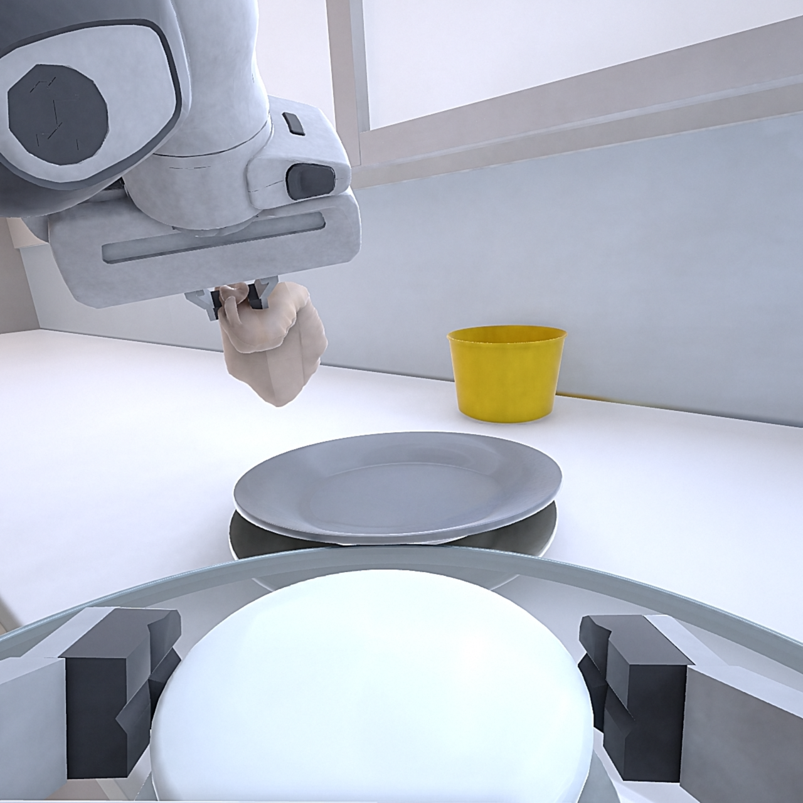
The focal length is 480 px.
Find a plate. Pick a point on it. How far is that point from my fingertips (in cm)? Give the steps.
Where the fingertips would meet: at (381, 645), depth ≈ 8.6 cm
Plate: at (438, 501), depth ≈ 32.4 cm
Ahead = object depth − fingertip depth = 32.4 − 8.6 = 23.8 cm
Right of the fingertips ≈ 2.8 cm
Down from the fingertips ≈ 2.4 cm
Straight-line distance = √(ahead² + right² + down²) = √(23.8² + 2.8² + 2.4²) = 24.1 cm
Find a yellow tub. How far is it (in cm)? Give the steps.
Location: (490, 391)
Opposite edges: (453, 374), (558, 374)
Span in pixels = 558 − 453 = 105 px
Actual span ≈ 12.1 cm
Depth = focal length × actual span / span in pixels = 480 × 12.1 / 105 = 55.3 cm
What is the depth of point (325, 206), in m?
0.315
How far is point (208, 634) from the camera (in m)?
0.083
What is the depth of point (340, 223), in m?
0.339
